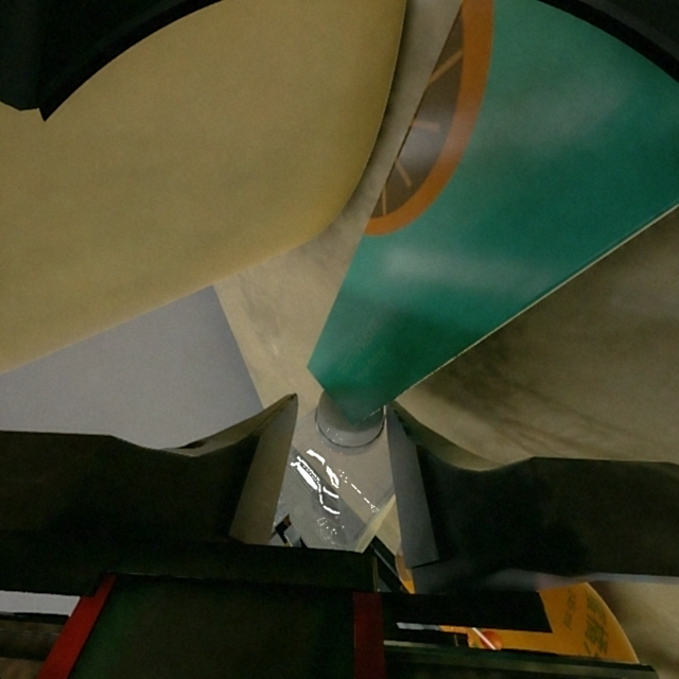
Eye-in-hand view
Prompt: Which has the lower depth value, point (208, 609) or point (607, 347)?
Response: point (208, 609)

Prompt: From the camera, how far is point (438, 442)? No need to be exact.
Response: 9 cm

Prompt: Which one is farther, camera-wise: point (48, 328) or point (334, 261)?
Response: point (334, 261)

